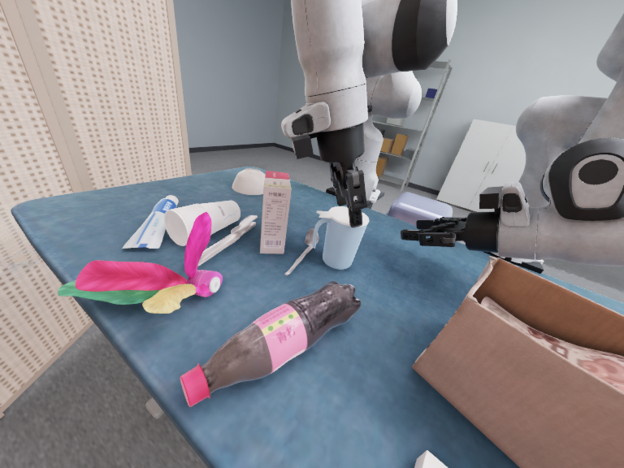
A grasp on the cola bottle at (266,337) requires a jaw opening of about six centimetres.
A ruler laid along the cola bottle at (266,337) would read about twenty-one centimetres.
Comparing the cola bottle at (266,337) and the pale blue cup at (340,253), the smaller distance from the camera belongs to the cola bottle.
The colourful feathered toy appears at a camera distance of twenty-five centimetres.
